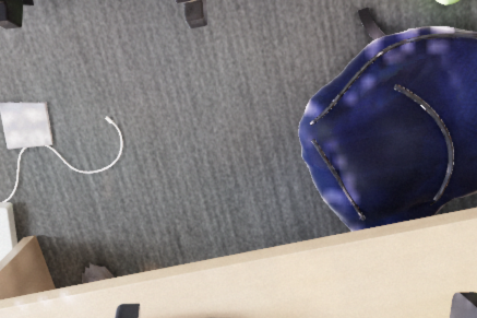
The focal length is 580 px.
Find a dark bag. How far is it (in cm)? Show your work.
Position in the image: (457, 109)
Edges: (419, 27), (453, 198)
Apparent size = √((453 - 419)² + (198 - 27)²) = 174 px
Physical size ≈ 33.8 cm
Depth = focal length × physical size / apparent size = 580 × 33.8 / 174 = 112.7 cm
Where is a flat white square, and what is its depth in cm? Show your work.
Position in the image: (20, 128)
Edges: (3, 126), (49, 120)
Apparent size = √((49 - 3)² + (126 - 120)²) = 46 px
Physical size ≈ 11.0 cm
Depth = focal length × physical size / apparent size = 580 × 11.0 / 46 = 138.7 cm
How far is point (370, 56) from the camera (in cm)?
109.9
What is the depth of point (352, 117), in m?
1.111
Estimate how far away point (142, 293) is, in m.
0.623
